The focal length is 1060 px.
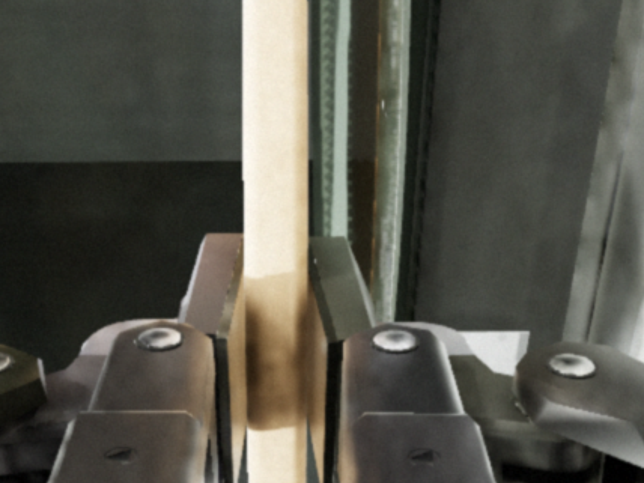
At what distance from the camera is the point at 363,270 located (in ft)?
0.892

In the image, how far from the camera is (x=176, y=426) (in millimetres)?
94

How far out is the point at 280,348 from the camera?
143 millimetres

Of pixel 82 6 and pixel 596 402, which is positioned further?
pixel 82 6

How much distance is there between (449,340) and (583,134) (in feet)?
0.383

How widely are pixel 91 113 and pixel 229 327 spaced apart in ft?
1.833

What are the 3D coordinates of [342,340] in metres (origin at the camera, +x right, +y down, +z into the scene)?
(0.002, 0.012, 0.127)

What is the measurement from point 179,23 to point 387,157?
18.37 inches

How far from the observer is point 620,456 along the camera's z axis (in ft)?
0.346

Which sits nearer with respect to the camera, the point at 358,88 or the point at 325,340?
the point at 325,340

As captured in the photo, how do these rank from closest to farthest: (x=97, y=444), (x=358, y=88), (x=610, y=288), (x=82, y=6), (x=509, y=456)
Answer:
(x=97, y=444), (x=509, y=456), (x=610, y=288), (x=358, y=88), (x=82, y=6)

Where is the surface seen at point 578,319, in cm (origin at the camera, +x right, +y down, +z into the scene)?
(6.9, 2.1, 28.7)

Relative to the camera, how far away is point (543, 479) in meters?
0.114

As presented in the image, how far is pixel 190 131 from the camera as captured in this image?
2.210 ft

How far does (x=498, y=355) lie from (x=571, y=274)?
0.094 feet

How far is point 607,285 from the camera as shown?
247 millimetres

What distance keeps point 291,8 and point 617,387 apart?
0.064 m

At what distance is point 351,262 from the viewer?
0.492ft

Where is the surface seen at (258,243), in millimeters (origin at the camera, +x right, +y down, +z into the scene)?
(-8, 0, 139)

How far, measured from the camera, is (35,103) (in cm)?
65.7

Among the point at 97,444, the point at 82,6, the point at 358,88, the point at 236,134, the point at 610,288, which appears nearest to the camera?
the point at 97,444

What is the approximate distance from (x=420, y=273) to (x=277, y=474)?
4.28 inches

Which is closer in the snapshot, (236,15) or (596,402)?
(596,402)
